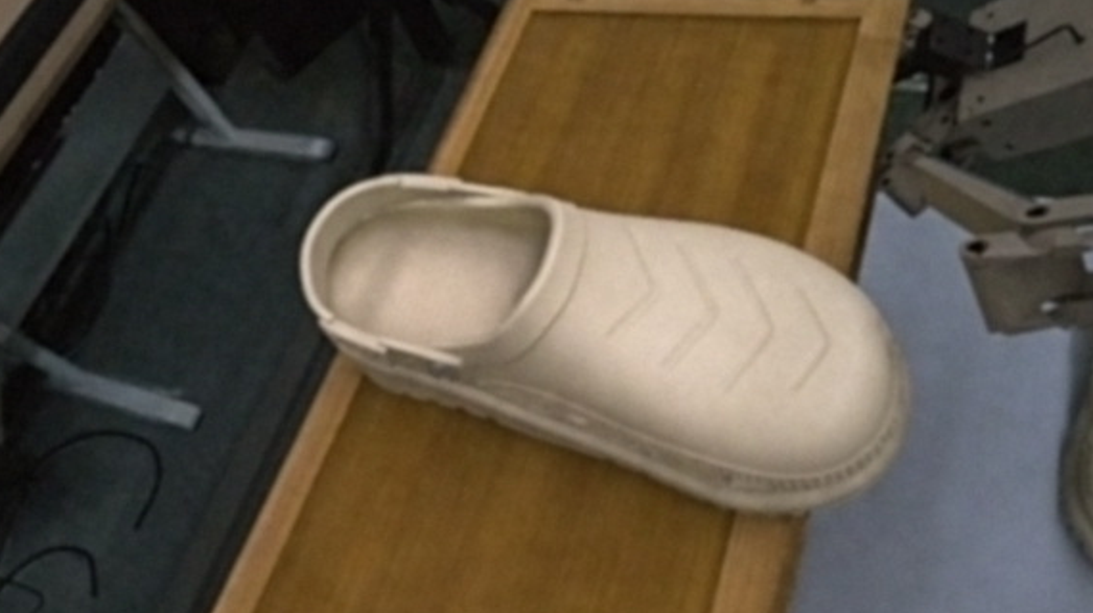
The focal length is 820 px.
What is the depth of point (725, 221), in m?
0.39
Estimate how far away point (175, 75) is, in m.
1.88
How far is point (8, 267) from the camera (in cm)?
161.9
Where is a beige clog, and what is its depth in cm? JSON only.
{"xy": [771, 341], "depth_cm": 28.8}
